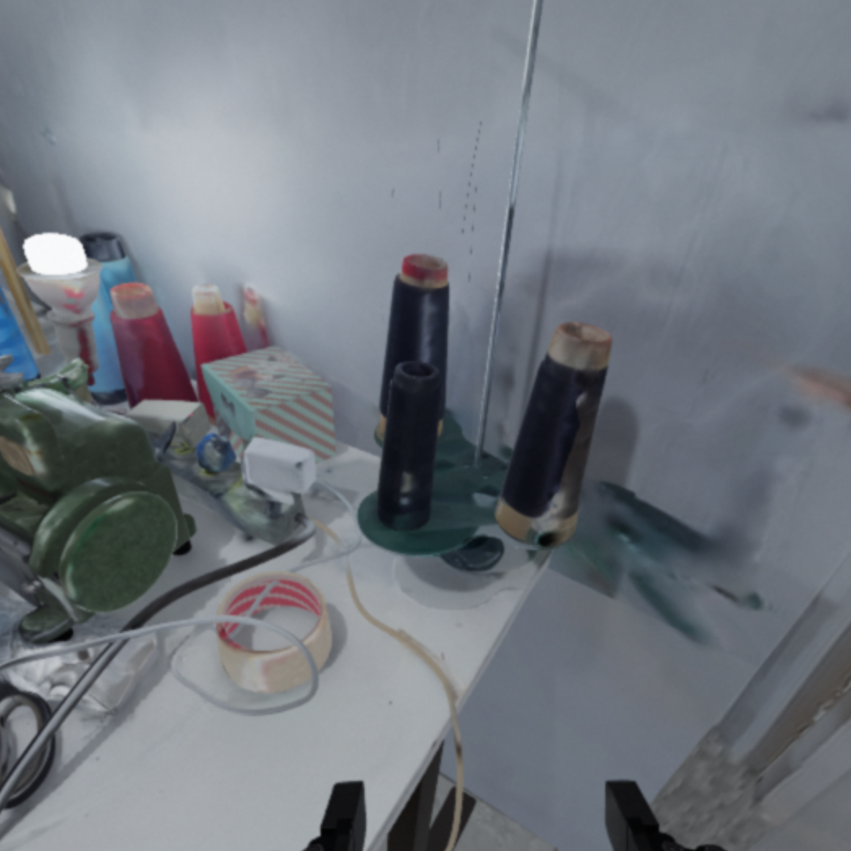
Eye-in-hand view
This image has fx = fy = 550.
### Move the jaws to point at the black thread cone at column 402, row 432: how far each way?
[A] left 42 mm, up 96 mm
[B] right 42 mm, down 96 mm
[C] right 42 mm, up 96 mm
[D] left 42 mm, down 96 mm
[A] left 42 mm, up 96 mm

### So if I just push forward from here, do I pass within 10 mm of the green thread stand at column 459, row 513?
[A] Yes
[B] No
[B] No

### From the wrist cam's point of view, where is the green overlock machine at column 52, row 511 relative to the gripper's aim, horizontally and vertically?
[A] right 290 mm, up 41 mm
[B] left 290 mm, down 41 mm
[C] right 290 mm, down 41 mm
[D] left 290 mm, up 41 mm
[D] left 290 mm, up 41 mm

### How far is the point at column 139, row 537 from the fingertips, broken down into sideways, up-down and forward-back?
[A] right 253 mm, up 13 mm, forward 285 mm
[B] left 253 mm, up 13 mm, forward 285 mm
[B] left 253 mm, up 13 mm, forward 285 mm

### In gripper coordinates, how is the point at column 124, row 427 offset from the fingertips?
[A] left 263 mm, up 99 mm, forward 298 mm
[B] right 263 mm, up 99 mm, forward 298 mm
[C] left 263 mm, down 99 mm, forward 298 mm
[D] right 263 mm, down 99 mm, forward 298 mm
[A] left 263 mm, up 99 mm, forward 298 mm

### Along the gripper's forward direction, how far do the fingertips have left to the point at column 0, row 388?
[A] 246 mm
[B] 499 mm
[A] 246 mm

